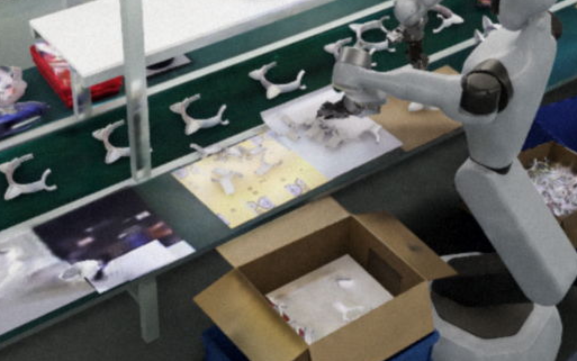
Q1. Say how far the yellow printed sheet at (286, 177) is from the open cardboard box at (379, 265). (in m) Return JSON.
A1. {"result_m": 0.40}

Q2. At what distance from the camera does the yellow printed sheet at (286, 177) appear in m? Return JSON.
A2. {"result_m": 3.15}

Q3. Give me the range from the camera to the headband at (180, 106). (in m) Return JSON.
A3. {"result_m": 3.37}

